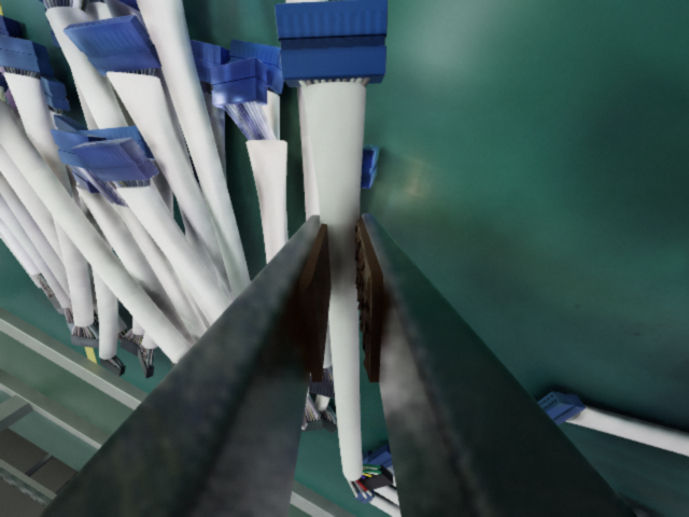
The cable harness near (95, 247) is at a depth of 132 millimeters.
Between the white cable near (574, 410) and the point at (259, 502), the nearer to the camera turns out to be the point at (259, 502).
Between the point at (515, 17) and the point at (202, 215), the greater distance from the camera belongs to the point at (202, 215).
